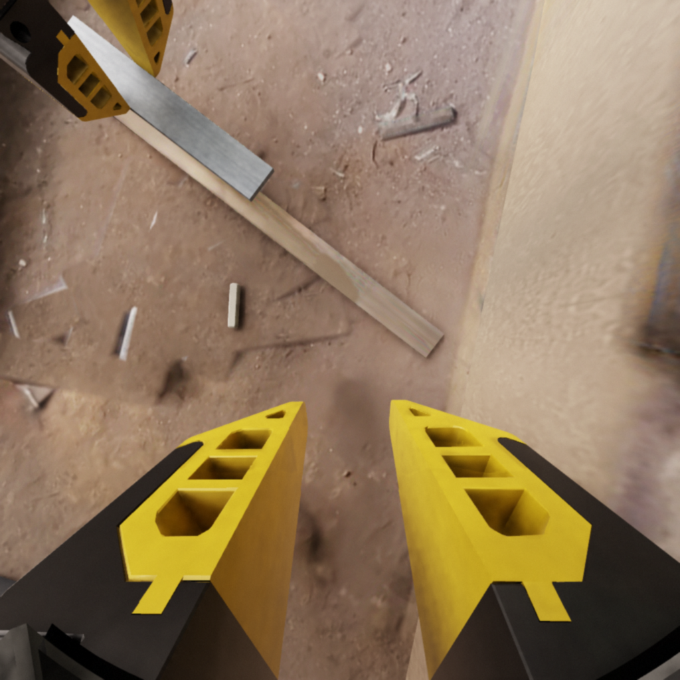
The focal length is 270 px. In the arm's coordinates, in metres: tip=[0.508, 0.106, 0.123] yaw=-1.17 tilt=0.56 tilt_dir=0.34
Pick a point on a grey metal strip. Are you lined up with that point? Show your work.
Grey metal strip: at (243, 171)
Where the gripper would land: (342, 377)
Offset right in the picture ≈ -0.058 m
Offset up in the picture ≈ 0.130 m
Picture right, in the arm's axes = (cos(yaw), sin(yaw)) = (cos(-1.17), sin(-1.17)) = (0.390, -0.921)
Picture up, in the arm's axes = (-sin(yaw), cos(yaw)) = (0.921, 0.390)
Move = offset right × picture right + offset up × picture up = -0.058 × (0.390, -0.921) + 0.130 × (0.921, 0.390) = (0.097, 0.104) m
Target = tip + move = (0.508, 0.106) + (0.097, 0.104) = (0.605, 0.210) m
Distance to move = √(0.097² + 0.104²) = 0.142 m
Lined up (within 0.02 m)? 0.142 ≥ 0.02, so no
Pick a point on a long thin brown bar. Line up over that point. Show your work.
Long thin brown bar: at (278, 218)
Where the gripper would land: (342, 377)
Offset right in the picture ≈ -0.048 m
Offset up in the picture ≈ 0.126 m
Picture right, in the arm's axes = (cos(yaw), sin(yaw)) = (cos(-1.17), sin(-1.17)) = (0.390, -0.921)
Picture up, in the arm's axes = (-sin(yaw), cos(yaw)) = (0.921, 0.390)
Move = offset right × picture right + offset up × picture up = -0.048 × (0.390, -0.921) + 0.126 × (0.921, 0.390) = (0.097, 0.093) m
Target = tip + move = (0.508, 0.106) + (0.097, 0.093) = (0.605, 0.199) m
Distance to move = √(0.097² + 0.093²) = 0.134 m
Already lined up (within 0.02 m)? 0.134 ≥ 0.02, so no
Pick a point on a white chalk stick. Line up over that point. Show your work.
White chalk stick: at (232, 317)
Where the gripper would land: (342, 377)
Offset right in the picture ≈ -0.085 m
Offset up in the picture ≈ 0.049 m
Picture right, in the arm's axes = (cos(yaw), sin(yaw)) = (cos(-1.17), sin(-1.17)) = (0.390, -0.921)
Picture up, in the arm's axes = (-sin(yaw), cos(yaw)) = (0.921, 0.390)
Move = offset right × picture right + offset up × picture up = -0.085 × (0.390, -0.921) + 0.049 × (0.921, 0.390) = (0.012, 0.097) m
Target = tip + move = (0.508, 0.106) + (0.012, 0.097) = (0.520, 0.203) m
Distance to move = √(0.012² + 0.097²) = 0.098 m
Already lined up (within 0.02 m)? 0.098 ≥ 0.02, so no
